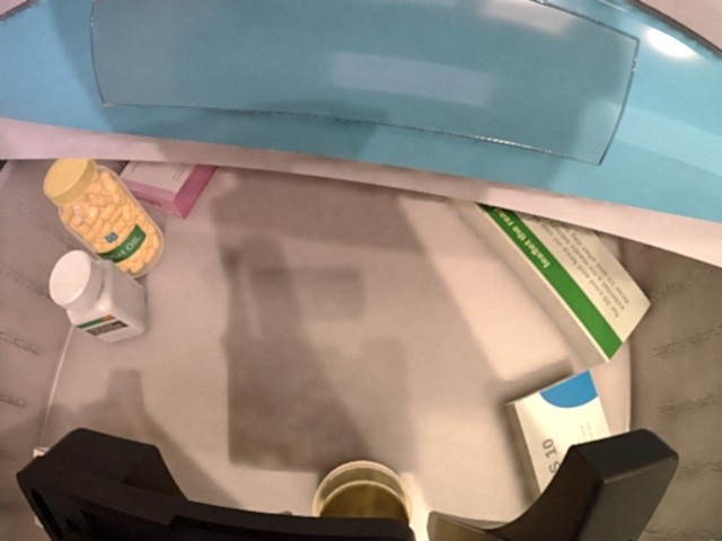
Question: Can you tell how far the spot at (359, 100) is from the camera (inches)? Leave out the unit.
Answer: 2.6

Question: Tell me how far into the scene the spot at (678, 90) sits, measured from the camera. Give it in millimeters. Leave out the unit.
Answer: 50

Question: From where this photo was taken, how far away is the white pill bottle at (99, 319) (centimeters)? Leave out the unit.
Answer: 16.7

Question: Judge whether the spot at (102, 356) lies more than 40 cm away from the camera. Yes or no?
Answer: No.

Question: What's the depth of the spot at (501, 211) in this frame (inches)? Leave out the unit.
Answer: 8.6

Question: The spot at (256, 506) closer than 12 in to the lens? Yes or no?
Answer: Yes.

